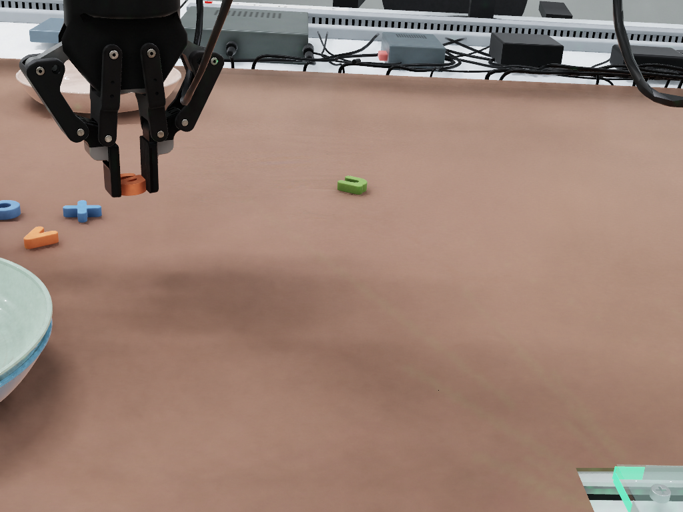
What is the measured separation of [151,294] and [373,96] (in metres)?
0.64

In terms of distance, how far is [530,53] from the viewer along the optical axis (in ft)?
4.58

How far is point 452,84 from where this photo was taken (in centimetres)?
126.8

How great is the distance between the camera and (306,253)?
69.1 centimetres

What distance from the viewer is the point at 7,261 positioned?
0.55m

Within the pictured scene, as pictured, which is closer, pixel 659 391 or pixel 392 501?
pixel 392 501

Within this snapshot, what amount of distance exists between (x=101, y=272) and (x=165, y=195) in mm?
168

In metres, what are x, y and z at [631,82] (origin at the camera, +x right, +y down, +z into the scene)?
(0.474, -0.284, 1.410)

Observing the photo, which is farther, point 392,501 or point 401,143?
point 401,143

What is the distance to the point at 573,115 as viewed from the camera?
3.743 feet

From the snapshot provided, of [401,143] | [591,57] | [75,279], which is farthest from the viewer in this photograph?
[591,57]

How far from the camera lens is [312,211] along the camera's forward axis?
77.4 cm

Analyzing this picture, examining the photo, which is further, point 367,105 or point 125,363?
point 367,105

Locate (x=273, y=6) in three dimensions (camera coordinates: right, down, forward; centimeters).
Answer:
(-13.3, -49.2, 170.0)

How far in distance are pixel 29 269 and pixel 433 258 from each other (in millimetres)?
310

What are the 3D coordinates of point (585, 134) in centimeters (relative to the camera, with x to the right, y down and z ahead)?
(29.9, -14.9, 105.7)

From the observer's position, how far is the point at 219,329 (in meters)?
0.57

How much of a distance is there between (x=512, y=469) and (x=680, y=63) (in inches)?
44.33

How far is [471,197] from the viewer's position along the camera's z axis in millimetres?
830

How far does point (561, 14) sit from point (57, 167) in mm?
1811

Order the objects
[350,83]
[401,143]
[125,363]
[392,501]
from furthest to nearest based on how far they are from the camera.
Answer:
[350,83], [401,143], [125,363], [392,501]

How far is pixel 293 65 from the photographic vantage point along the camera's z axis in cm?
138.5

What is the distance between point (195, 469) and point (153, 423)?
0.155 feet
